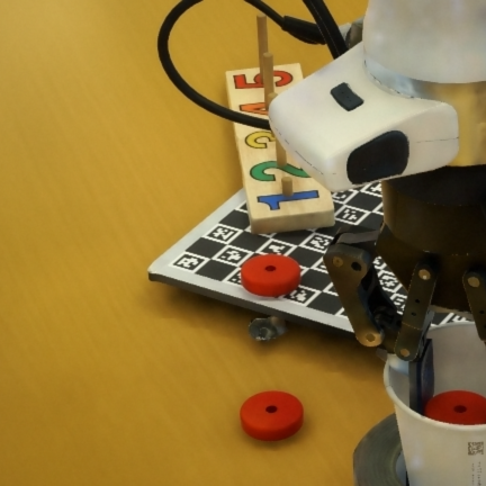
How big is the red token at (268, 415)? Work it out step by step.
Actual span ≈ 3.7 cm
Edge pixels: (239, 415), (303, 415)
Span in pixels = 303 - 239 = 64 px
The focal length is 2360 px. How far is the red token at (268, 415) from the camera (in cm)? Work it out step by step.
Distance from the camera = focal length * actual span / span in pixels = 2360 * 3.7 / 64 = 136.4 cm
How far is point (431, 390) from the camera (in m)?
1.25
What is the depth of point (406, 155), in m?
1.09
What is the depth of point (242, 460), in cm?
134.6
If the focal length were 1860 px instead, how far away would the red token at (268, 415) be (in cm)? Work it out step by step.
Distance from the camera = focal length * actual span / span in pixels = 1860 * 3.7 / 64 = 107.5 cm
